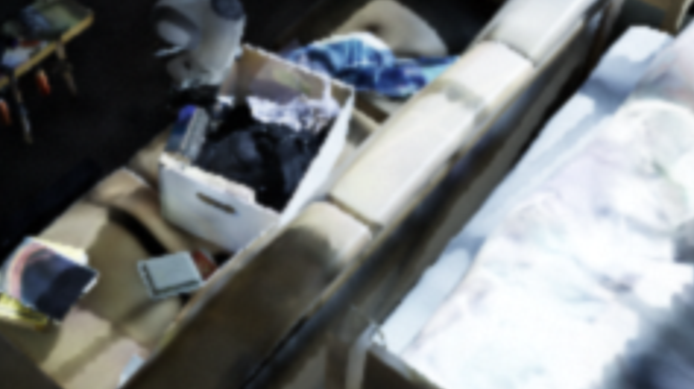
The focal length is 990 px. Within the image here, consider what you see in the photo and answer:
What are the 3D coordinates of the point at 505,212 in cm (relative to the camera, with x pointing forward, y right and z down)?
(216.4, 33.0, 3.6)

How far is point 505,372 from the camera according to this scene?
1.84 m

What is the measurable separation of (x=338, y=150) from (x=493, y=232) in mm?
581

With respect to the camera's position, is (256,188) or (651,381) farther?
(256,188)

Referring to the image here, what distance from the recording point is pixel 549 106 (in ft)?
9.32

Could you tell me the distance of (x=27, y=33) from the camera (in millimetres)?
2371

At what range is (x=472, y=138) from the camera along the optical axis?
2.18 metres

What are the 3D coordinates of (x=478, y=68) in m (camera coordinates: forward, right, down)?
(2.212, 0.283, -0.275)

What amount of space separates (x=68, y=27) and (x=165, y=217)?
1.753 ft

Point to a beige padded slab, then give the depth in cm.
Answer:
[452, 112], 212.9 cm

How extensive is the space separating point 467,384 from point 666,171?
0.74 meters

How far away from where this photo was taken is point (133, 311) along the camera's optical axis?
221.9cm

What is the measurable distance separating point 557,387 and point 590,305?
0.674ft

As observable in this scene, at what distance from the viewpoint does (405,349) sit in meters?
1.91

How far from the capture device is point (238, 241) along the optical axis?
7.617ft

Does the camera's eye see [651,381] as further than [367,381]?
Yes

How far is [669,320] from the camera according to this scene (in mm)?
1992
